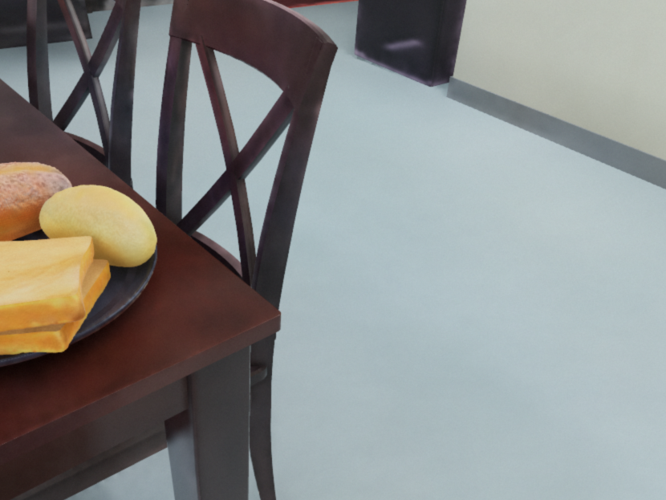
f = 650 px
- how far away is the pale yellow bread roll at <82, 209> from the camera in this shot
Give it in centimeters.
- ~54cm
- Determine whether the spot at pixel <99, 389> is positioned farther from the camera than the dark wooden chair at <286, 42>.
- no
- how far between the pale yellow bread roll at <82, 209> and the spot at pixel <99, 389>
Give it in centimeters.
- ~16cm
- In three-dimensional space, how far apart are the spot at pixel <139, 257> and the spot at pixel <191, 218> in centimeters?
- ~54cm
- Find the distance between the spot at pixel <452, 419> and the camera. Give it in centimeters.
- ~148cm
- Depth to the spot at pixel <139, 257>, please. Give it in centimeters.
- ~55cm
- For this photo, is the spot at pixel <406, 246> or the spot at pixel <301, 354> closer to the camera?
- the spot at pixel <301, 354>
